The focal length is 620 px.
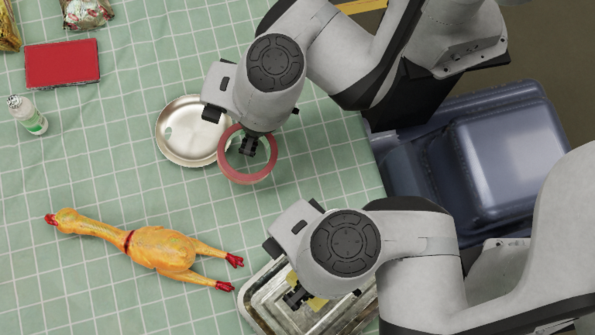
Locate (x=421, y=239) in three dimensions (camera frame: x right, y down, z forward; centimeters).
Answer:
(13.0, 7.6, 65.4)

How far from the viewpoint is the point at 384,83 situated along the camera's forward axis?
787 millimetres

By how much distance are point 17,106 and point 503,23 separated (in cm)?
89.5

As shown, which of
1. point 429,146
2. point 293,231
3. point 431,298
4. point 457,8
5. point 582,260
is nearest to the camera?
point 582,260

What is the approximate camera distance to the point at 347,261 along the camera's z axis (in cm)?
61.9

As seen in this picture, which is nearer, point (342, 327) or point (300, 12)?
point (300, 12)

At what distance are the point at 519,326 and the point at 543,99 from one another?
0.71 m

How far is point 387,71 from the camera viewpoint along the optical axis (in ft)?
2.53

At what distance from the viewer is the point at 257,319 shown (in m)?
1.03

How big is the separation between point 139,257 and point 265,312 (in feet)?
0.75

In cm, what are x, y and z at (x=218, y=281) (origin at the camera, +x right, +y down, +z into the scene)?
(-13.4, 19.2, 104.5)

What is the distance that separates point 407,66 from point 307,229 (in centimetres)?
60.9

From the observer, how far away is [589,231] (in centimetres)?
48.9

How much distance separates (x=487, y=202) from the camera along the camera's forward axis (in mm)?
1094

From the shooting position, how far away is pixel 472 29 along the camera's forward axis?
109.9 centimetres

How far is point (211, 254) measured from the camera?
1.06 m

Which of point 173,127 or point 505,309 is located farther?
point 173,127
